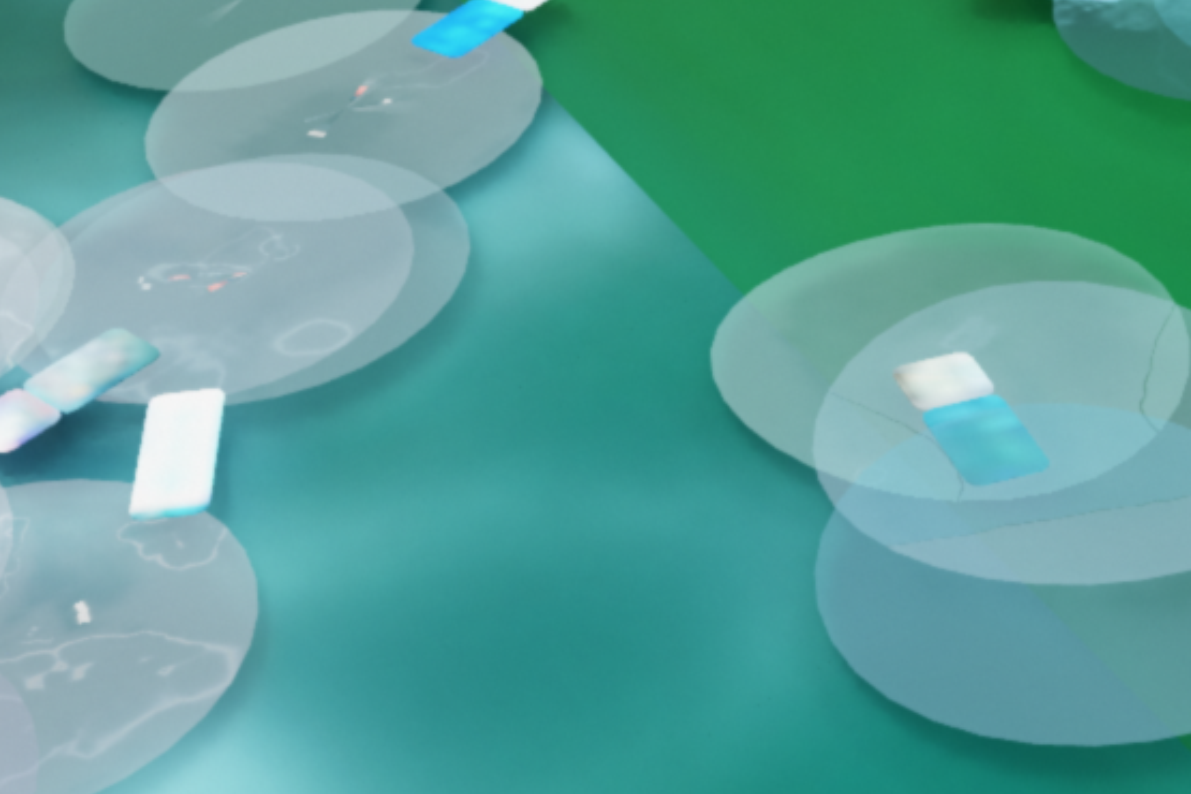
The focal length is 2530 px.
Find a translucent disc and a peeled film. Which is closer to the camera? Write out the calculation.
Translucent disc: at (1082, 647), depth ≈ 20.1 cm
Peeled film: at (477, 80), depth ≈ 27.9 cm
Comparison: 20.1 < 27.9
Answer: translucent disc
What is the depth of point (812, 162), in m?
0.27
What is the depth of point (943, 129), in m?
0.27
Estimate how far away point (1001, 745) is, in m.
0.20
